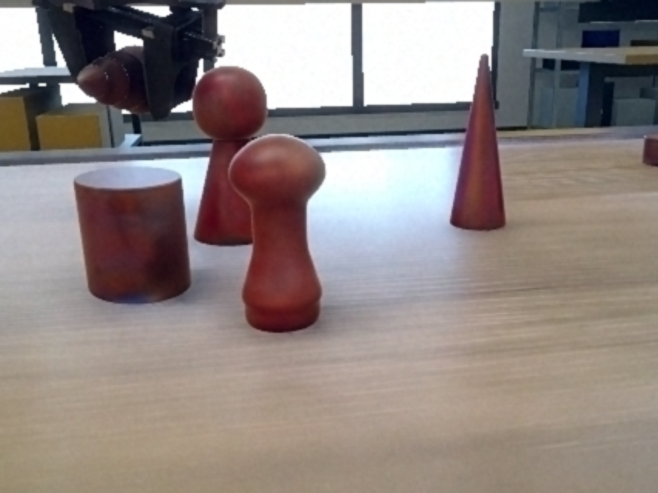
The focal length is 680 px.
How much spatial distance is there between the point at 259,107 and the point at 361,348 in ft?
0.430

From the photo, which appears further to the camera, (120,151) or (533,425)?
(120,151)

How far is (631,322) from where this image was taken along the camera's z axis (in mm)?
204

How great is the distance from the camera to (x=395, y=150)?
0.514 meters

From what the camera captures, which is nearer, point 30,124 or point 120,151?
point 120,151

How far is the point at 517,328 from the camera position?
0.202 meters

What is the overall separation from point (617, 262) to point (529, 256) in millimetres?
32

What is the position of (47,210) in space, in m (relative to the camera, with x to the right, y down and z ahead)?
(-0.147, -0.019, 0.359)

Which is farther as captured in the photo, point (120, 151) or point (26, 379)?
point (120, 151)

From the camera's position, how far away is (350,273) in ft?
0.830

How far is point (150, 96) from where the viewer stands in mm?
330

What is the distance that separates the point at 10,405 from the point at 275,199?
0.085m

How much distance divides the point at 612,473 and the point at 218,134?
20.2 centimetres

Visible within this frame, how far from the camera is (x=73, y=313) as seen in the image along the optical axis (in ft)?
0.733

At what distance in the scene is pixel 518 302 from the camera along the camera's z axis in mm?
222

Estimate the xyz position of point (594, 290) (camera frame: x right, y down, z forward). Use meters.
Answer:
(0.091, 0.015, 0.230)

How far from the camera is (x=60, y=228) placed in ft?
1.060
